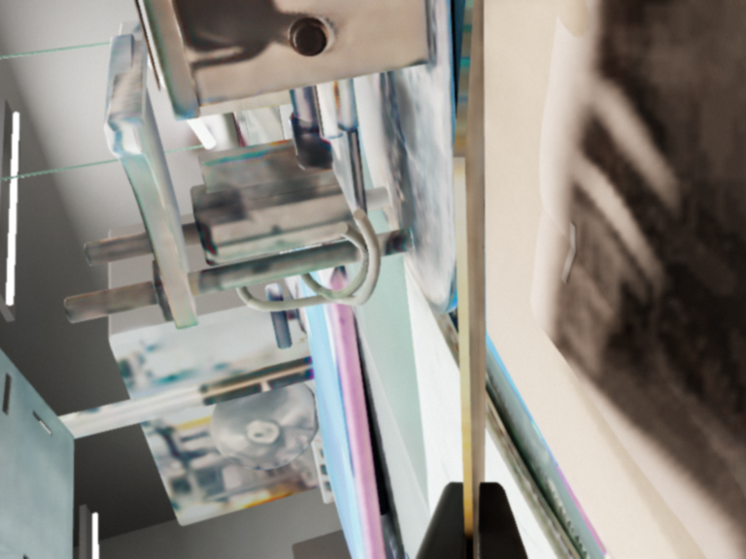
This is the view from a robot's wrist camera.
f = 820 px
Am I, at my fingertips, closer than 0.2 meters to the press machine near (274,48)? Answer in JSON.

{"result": false}

